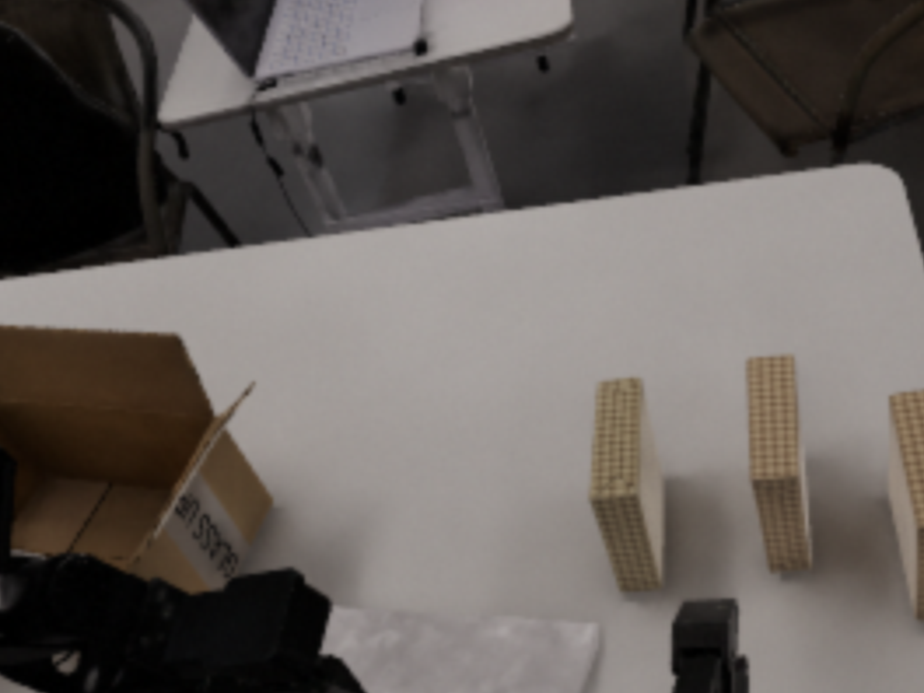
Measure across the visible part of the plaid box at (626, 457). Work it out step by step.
Actual size ~ 14.0 cm
Endpoints: (623, 590), (629, 378)
Size in the image = sqrt((629 - 623)**2 + (590 - 378)**2) = 212 px
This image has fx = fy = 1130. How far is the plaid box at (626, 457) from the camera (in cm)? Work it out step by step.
Distance from the camera = focal length * actual size / size in the image = 1130 * 14.0 / 212 = 74.6 cm
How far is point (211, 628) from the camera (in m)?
0.533
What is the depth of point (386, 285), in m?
1.042
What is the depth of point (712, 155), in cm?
238.5
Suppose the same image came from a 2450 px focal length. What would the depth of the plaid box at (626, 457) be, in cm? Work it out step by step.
Distance from the camera = focal length * actual size / size in the image = 2450 * 14.0 / 212 = 161.8 cm
